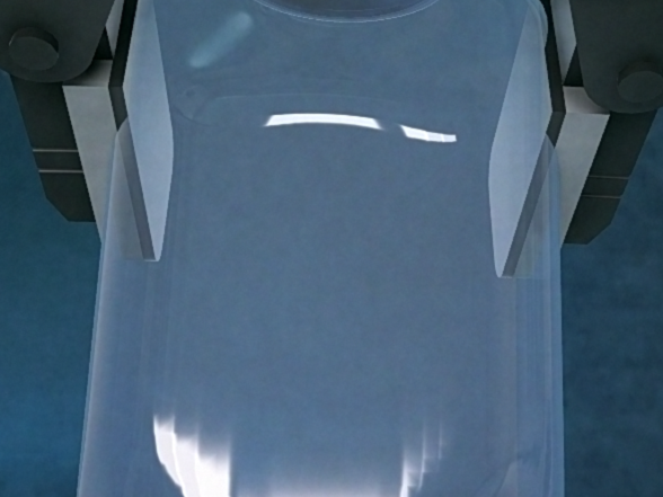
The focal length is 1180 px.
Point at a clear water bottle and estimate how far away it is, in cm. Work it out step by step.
Pixel: (351, 287)
Edge pixels: (101, 240), (560, 240)
Span in the image = 560 − 101 = 459 px
Real span ≈ 5.1 cm
Distance = focal length × real span ÷ span in the image = 1180 × 5.1 ÷ 459 = 13.1 cm
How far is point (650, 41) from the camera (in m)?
0.123
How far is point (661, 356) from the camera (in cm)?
36.1
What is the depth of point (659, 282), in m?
0.369
